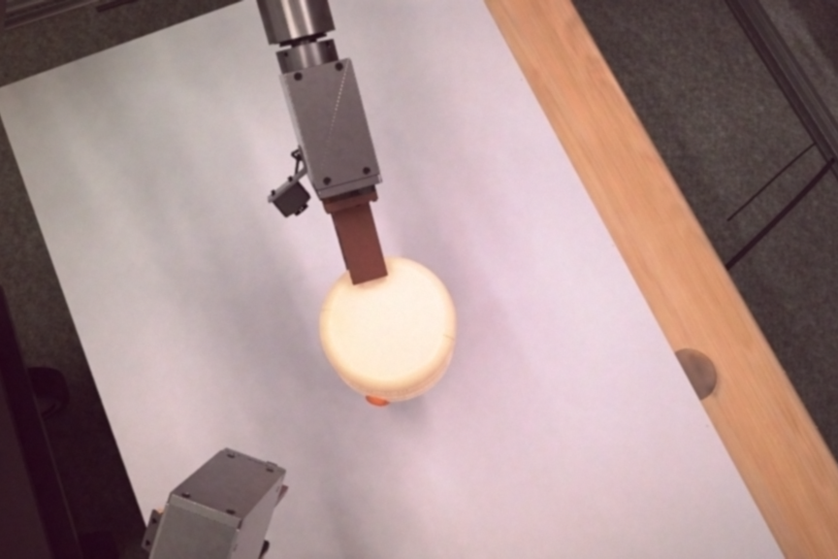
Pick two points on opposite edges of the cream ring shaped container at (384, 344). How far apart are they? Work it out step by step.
Actual size ≈ 10.0 cm
Edges: (326, 353), (453, 306)
Size in the image = √((453 − 326)² + (353 − 306)²) = 135 px
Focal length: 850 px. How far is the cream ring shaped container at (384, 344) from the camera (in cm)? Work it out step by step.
Distance = focal length × actual size / size in the image = 850 × 10.0 / 135 = 63.0 cm
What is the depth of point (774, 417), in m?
0.820
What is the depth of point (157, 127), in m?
0.838
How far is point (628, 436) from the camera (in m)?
0.785
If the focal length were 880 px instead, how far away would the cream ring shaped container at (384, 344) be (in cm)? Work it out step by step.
Distance = focal length × actual size / size in the image = 880 × 10.0 / 135 = 65.2 cm
